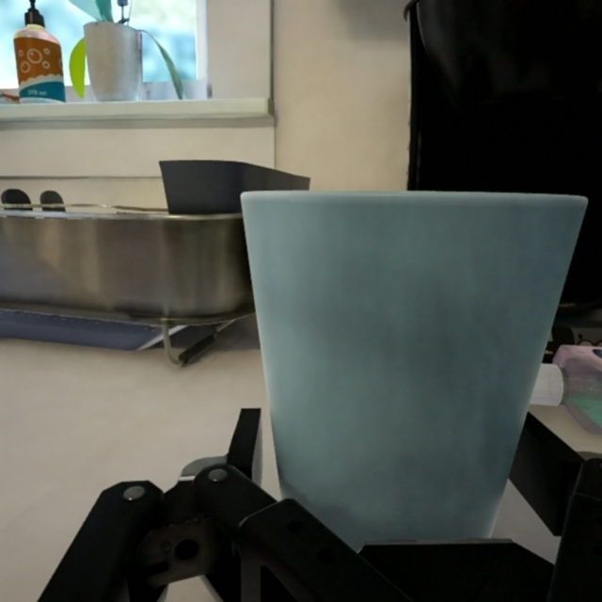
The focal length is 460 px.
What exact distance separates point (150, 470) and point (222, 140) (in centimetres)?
56.5

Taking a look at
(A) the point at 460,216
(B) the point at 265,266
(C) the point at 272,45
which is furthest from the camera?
(C) the point at 272,45

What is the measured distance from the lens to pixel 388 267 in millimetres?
89

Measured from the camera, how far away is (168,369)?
354 mm

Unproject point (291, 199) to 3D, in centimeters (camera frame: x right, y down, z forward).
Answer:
(-0.2, -2.1, 9.5)

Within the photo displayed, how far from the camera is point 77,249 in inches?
13.43

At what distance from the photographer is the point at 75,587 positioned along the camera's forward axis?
7.8cm

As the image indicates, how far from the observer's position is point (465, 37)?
356 millimetres

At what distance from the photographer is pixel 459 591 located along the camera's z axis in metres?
0.079

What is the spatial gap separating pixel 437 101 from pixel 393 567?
477mm

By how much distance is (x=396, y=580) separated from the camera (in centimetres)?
8.1

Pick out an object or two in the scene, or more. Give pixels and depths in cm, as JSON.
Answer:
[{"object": "steel dish rack", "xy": [150, 271], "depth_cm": 33.0}, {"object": "light teal cup", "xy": [427, 327], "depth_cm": 9.2}, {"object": "potted plant", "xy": [112, 81], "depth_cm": 67.0}, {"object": "orange soap bottle", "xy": [39, 67], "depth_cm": 71.0}]

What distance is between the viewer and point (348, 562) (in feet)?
0.250

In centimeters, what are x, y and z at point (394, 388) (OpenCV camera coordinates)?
(2.0, 1.9, 9.8)

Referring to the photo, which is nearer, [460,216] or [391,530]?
[460,216]

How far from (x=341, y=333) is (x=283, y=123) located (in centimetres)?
62.4

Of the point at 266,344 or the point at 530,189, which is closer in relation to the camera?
the point at 266,344

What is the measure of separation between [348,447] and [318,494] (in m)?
0.019
